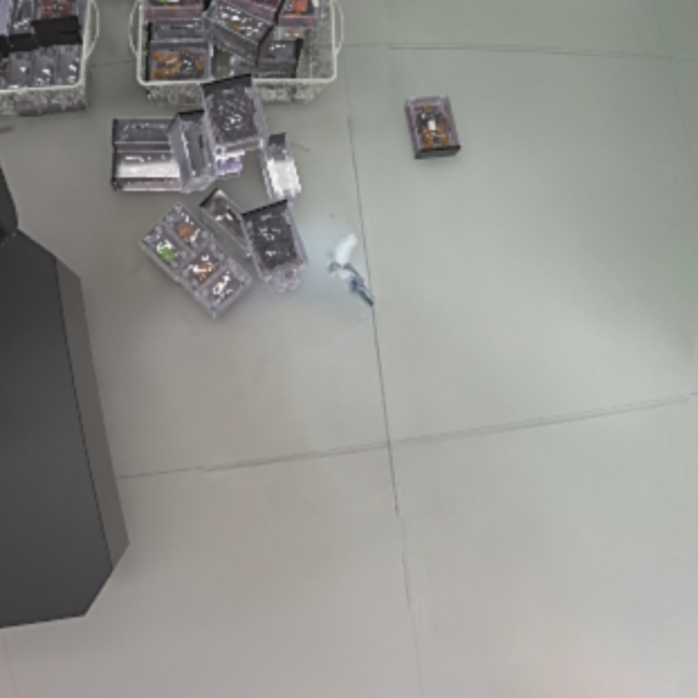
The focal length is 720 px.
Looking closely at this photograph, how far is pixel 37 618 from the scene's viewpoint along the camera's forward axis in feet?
3.19

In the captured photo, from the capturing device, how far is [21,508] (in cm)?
98.1

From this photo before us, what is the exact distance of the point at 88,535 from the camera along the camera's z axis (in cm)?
99.7

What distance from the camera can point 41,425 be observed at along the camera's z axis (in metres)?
1.00

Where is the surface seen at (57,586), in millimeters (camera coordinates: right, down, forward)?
(-442, 356, 982)

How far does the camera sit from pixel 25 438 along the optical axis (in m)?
0.99

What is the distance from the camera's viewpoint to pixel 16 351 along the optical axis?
99.6 centimetres

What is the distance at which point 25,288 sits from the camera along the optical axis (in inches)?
39.54

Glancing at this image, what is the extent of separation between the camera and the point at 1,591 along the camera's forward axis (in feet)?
3.17

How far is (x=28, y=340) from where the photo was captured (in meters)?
1.00
